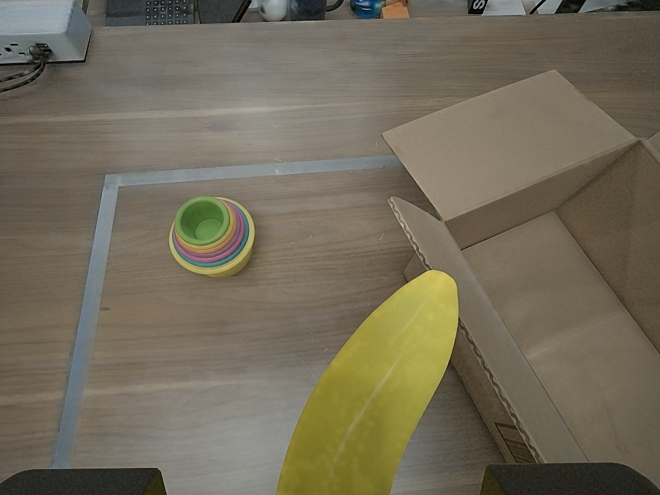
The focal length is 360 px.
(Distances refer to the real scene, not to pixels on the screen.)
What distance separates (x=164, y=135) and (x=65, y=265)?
0.642 feet

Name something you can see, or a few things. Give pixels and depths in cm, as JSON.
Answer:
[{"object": "teal stacking cup", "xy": [224, 260], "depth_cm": 35.5}, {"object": "yellow banana", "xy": [414, 338], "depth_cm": 12.5}, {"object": "green stacking cup", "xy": [198, 222], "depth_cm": 36.9}, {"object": "large yellow stacking cup", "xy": [244, 254], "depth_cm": 36.4}, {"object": "small yellow stacking cup", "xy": [203, 248], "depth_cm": 33.9}]

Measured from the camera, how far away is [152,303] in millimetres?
389

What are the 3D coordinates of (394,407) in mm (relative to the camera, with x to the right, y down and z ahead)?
(21, 53, 120)

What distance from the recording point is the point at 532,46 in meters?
0.559

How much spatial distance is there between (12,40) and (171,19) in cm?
38.0

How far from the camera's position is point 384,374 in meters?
0.120

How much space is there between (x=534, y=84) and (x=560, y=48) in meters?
0.290

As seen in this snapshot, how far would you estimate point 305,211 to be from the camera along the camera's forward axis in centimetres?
43.7

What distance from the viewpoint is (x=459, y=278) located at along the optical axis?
8.56 inches

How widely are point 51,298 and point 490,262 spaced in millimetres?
480

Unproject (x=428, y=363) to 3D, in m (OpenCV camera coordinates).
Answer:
(0.034, 0.040, 0.126)

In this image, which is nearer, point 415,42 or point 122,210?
point 122,210

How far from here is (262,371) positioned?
367 mm

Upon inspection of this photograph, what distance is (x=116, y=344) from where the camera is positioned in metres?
0.372

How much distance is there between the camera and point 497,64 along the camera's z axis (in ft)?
1.776

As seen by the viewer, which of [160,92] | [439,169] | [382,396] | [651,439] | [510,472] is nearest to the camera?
[510,472]

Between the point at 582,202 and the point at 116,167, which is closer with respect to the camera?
the point at 582,202
